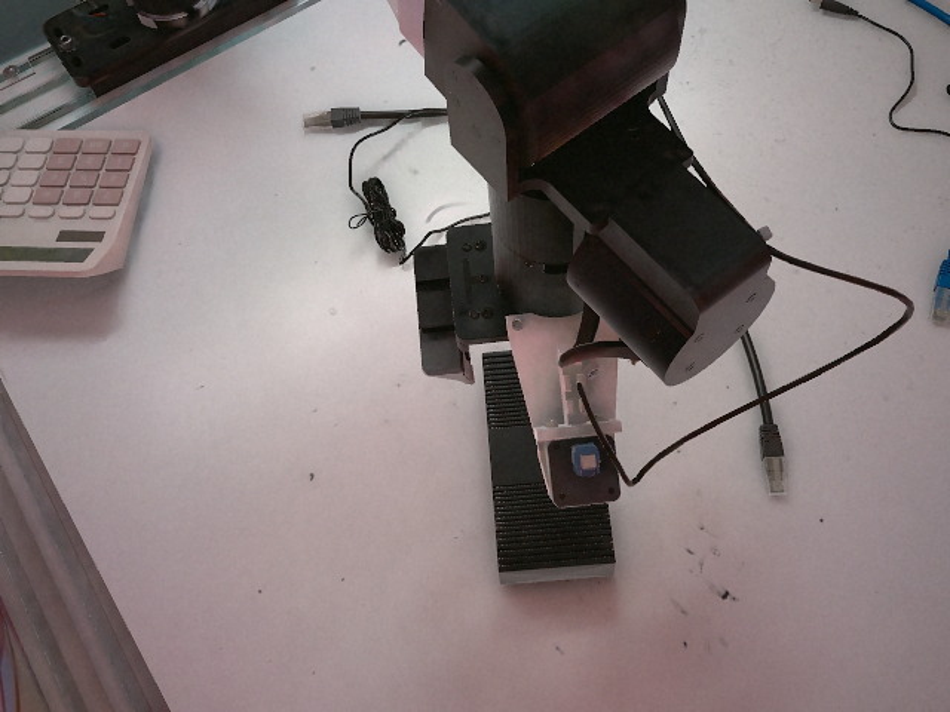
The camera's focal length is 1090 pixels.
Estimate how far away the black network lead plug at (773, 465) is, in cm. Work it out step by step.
Physical size ≈ 4.4 cm
Opposite edges: (769, 424), (776, 495)
Size in pixels = √((776 − 769)² + (495 − 424)²) = 71 px
Depth = focal length × physical size ÷ size in pixels = 1090 × 4.4 ÷ 71 = 67.5 cm
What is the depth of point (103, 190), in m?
0.760
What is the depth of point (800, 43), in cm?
80.9
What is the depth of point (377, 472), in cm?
67.6
